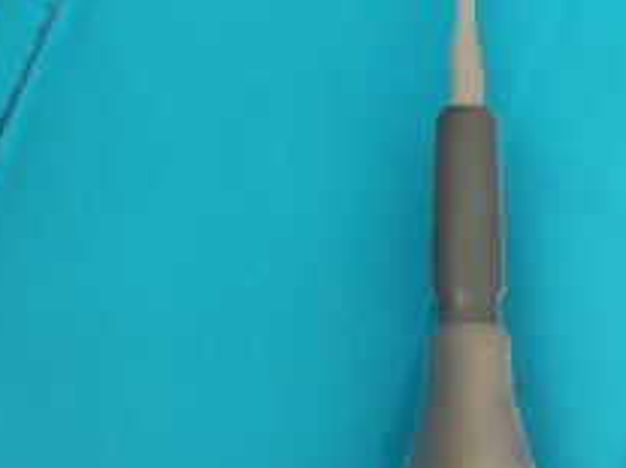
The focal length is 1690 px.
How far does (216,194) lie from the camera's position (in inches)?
5.33

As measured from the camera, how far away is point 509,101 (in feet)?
0.447

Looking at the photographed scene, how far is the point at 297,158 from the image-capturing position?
0.446 ft

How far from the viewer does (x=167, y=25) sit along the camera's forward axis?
0.452 ft

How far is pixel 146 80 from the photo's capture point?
0.450 feet

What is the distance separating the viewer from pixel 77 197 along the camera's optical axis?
136mm

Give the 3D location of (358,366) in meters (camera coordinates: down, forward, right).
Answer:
(0.010, 0.133, 0.004)

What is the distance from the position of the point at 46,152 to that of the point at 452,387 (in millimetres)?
38

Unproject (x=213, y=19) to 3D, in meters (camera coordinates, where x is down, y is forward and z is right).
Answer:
(-0.018, 0.138, -0.008)

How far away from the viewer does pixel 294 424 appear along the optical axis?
0.132 meters

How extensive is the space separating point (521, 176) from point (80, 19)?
3.8 centimetres

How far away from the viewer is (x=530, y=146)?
0.448 feet

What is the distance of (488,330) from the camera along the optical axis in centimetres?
12.5

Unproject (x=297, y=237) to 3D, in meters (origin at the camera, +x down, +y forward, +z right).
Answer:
(0.000, 0.135, -0.001)
